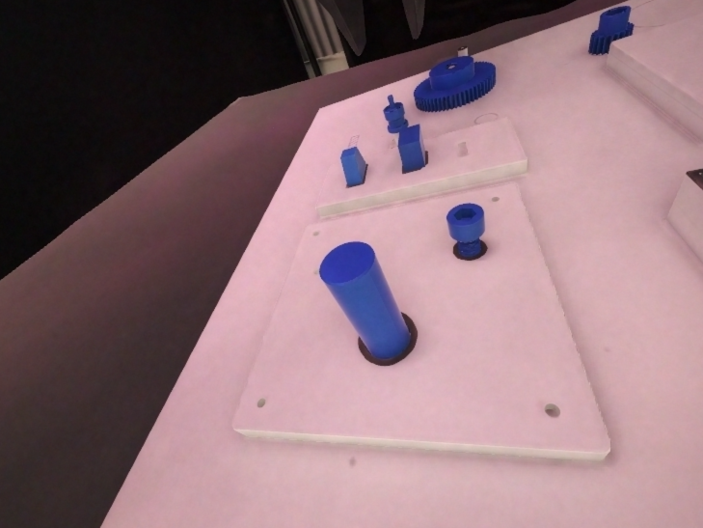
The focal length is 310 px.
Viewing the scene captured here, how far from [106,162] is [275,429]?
958 millimetres

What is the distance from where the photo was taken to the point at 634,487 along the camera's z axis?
0.070 metres

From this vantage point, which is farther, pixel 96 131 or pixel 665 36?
pixel 96 131

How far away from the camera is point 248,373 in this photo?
132 millimetres

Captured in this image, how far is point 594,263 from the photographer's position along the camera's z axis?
0.110 metres

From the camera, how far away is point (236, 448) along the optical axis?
0.363ft

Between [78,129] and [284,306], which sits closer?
[284,306]

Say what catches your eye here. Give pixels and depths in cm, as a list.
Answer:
- blue cylinder peg [351,278]: 7.7 cm
- large blue gear [438,88]: 23.9 cm
- small blue connector [392,114]: 20.3 cm
- blue block [357,169]: 18.5 cm
- blue socket-head screw [469,226]: 10.7 cm
- small blue gear [620,29]: 19.7 cm

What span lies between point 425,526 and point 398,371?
1.54 inches

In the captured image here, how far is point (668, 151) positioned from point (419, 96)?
0.165 metres

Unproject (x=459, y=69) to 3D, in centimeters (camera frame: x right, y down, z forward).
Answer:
(8.0, -14.4, 22.7)

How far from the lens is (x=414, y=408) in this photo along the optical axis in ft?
0.294

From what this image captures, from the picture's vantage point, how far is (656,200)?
0.387 feet

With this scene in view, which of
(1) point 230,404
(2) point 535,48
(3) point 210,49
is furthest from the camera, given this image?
(3) point 210,49

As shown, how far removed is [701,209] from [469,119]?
148 mm

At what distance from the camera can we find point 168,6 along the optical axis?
28.97 inches

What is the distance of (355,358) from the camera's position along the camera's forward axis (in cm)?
10.8

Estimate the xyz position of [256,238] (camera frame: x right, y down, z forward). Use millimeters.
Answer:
(-64, -17, 206)
